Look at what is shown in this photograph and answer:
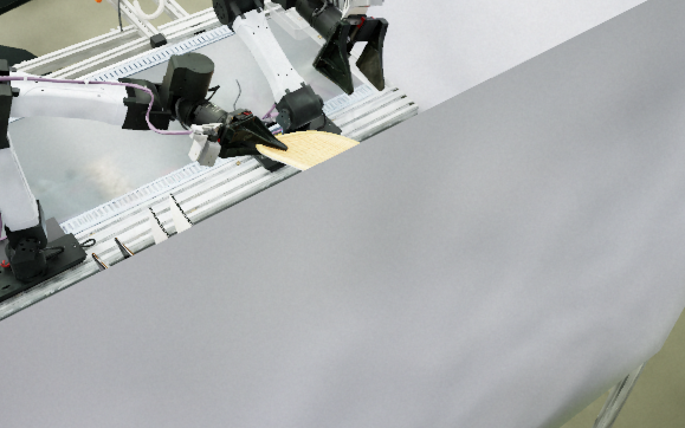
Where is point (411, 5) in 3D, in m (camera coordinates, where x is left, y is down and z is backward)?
(-0.149, -0.455, -1.894)

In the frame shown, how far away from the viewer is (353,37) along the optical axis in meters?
1.570

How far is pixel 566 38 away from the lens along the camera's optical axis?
155.1 cm

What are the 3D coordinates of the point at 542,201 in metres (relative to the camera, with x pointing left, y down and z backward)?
(-0.205, -0.013, -0.891)

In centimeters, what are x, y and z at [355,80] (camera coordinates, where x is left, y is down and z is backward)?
(-3.1, -32.0, -209.4)

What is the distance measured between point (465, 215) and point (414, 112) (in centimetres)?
127.6

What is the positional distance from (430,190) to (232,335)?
0.661 ft

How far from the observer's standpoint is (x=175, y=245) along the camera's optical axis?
56.8cm

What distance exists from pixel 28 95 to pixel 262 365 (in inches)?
31.46

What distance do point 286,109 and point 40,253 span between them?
559 millimetres

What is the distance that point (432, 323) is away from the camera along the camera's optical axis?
91.5cm

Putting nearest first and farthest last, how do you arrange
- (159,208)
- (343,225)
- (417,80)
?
(343,225) → (159,208) → (417,80)

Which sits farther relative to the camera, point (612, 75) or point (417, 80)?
point (417, 80)

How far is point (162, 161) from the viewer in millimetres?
1892

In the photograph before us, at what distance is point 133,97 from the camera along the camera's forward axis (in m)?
1.430

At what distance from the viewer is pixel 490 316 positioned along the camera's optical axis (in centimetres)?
100.9

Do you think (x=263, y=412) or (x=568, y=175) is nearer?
(x=263, y=412)

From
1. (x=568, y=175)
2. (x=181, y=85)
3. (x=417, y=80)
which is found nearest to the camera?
(x=568, y=175)

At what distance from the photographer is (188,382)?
68.7cm

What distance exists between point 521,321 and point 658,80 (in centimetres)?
35.4

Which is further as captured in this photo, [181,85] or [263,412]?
[181,85]

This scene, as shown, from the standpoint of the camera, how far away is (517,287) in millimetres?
1005

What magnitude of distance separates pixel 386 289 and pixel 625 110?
12.18 inches
